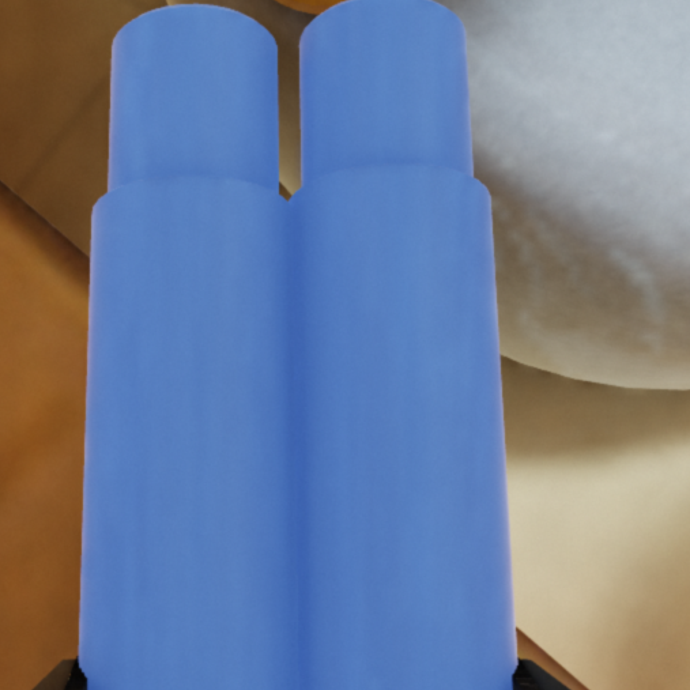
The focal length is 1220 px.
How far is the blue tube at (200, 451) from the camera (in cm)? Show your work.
True size ≈ 2.0 cm
Endpoints: (84, 451), (295, 451)
Apparent size = 295 − 84 = 211 px
Depth = focal length × true size / apparent size = 1220 × 2.0 / 211 = 11.6 cm
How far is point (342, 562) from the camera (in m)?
0.111
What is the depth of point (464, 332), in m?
0.116
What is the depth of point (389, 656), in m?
0.107
